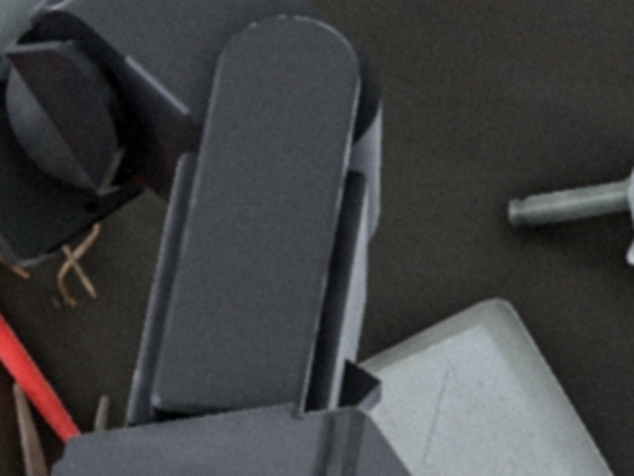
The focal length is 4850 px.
I need to know if the spot at [179, 269] is closer than 2 m to the camera.
[a] Yes
[b] No
-> a
please estimate depth for the spot at [353, 300]
[a] 1.4 m
[b] 0.8 m
-> a
Does the spot at [312, 187] sit beyond the 3 m mark from the camera?
[a] Yes
[b] No
-> b
Tell me how far into the scene the spot at [353, 140] sits, measured from the camera.
[a] 0.9 m
[b] 1.5 m
-> b
Estimate the distance from the camera to the spot at [206, 285].
[a] 3.4 m
[b] 2.2 m
[c] 1.4 m
-> c
depth from camera for the spot at [288, 177]
[a] 1.4 m
[b] 0.3 m
[c] 0.7 m
[d] 2.9 m
-> a
